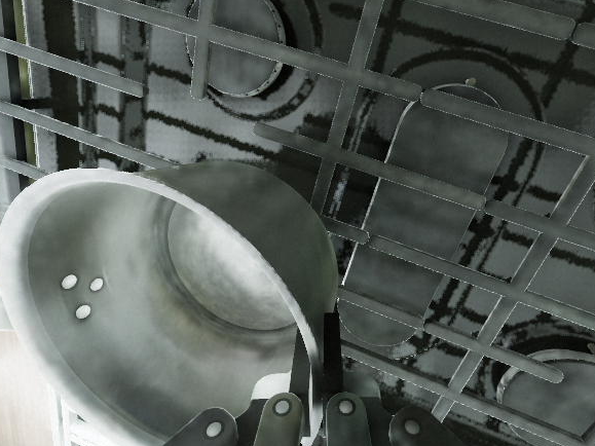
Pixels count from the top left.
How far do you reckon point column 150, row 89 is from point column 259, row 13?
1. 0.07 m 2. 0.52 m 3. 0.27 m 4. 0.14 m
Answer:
4
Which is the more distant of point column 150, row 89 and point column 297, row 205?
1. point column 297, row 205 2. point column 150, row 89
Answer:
2
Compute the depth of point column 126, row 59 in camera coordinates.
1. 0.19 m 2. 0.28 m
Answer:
2
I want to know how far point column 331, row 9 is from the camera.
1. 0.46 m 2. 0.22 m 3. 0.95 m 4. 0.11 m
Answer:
2
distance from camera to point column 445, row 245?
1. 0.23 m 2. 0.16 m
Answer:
1
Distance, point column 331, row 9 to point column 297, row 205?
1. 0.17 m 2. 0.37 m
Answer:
1
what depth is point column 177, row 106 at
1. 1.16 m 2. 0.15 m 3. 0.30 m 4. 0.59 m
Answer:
3
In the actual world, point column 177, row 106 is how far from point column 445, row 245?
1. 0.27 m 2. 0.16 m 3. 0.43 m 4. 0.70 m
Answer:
1
